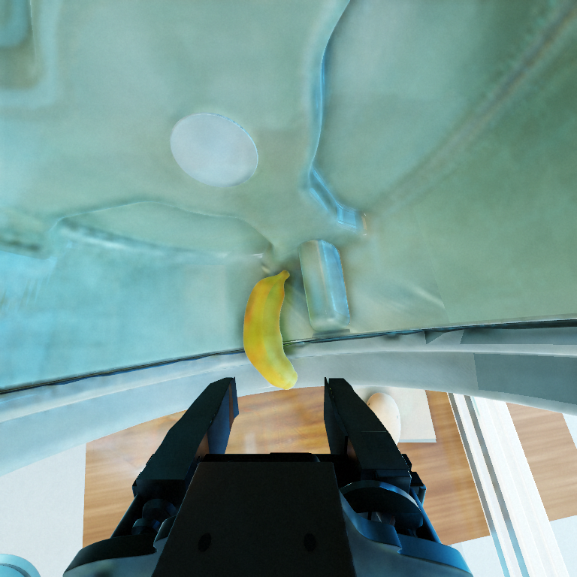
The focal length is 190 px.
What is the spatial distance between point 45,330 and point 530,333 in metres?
0.22

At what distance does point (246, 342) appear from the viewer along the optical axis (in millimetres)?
140

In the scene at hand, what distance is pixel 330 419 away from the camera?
8.9 cm

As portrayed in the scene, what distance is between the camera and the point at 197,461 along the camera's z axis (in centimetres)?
6.7

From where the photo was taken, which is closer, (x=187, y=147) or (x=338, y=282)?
(x=187, y=147)

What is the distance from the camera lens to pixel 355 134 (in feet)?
0.27

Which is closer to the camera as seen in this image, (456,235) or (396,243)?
(456,235)

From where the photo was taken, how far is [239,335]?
16.1 cm

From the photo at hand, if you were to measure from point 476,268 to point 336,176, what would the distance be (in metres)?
0.08

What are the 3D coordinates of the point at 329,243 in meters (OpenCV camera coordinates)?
(0.031, -0.034, 0.146)

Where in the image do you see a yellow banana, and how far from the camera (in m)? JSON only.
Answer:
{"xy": [270, 290], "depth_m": 0.144}

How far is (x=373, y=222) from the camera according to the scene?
13.5 centimetres

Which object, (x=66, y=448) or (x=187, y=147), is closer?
(x=187, y=147)

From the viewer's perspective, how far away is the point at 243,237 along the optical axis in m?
0.15

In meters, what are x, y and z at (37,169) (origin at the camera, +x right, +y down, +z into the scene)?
(-0.084, -0.040, 0.063)

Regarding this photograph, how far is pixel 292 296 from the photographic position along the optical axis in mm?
167

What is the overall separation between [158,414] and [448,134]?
241 mm

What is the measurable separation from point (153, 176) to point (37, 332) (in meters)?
0.10
